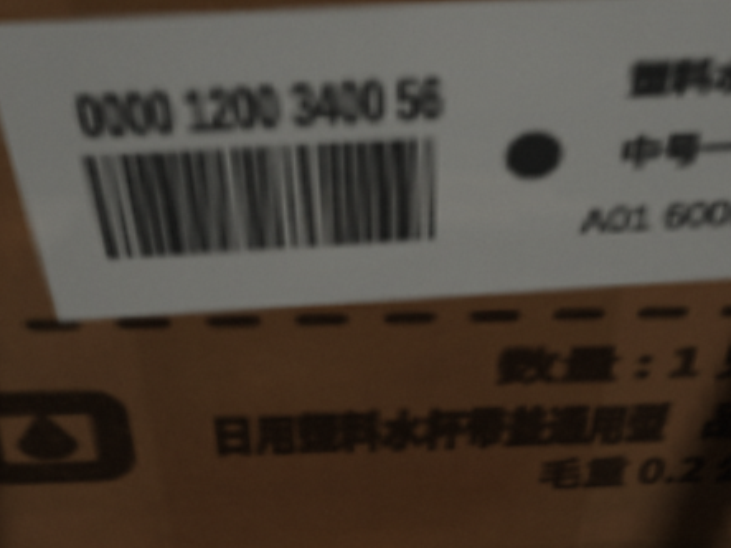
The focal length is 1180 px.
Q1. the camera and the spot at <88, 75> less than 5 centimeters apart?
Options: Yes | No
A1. No

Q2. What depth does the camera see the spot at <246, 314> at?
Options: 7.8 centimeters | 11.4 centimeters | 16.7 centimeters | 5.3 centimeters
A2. 11.4 centimeters

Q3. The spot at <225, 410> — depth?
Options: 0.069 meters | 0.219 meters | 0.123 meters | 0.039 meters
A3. 0.123 meters

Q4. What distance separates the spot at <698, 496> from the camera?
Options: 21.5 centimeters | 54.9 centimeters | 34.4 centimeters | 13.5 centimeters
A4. 13.5 centimeters

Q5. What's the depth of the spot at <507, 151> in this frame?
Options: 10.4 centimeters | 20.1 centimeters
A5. 10.4 centimeters

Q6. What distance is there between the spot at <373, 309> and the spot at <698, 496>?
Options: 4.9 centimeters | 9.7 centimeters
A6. 4.9 centimeters

